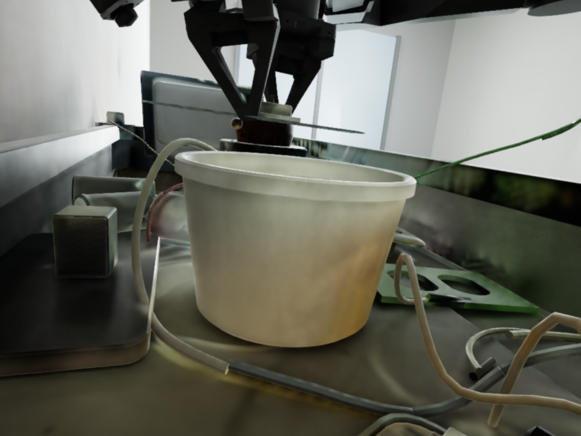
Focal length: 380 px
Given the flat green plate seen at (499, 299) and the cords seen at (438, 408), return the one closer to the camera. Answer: the cords
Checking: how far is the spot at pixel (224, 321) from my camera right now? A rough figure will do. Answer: approximately 17 cm
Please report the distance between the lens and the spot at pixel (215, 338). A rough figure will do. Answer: approximately 17 cm
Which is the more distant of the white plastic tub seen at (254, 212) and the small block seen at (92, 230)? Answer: the small block
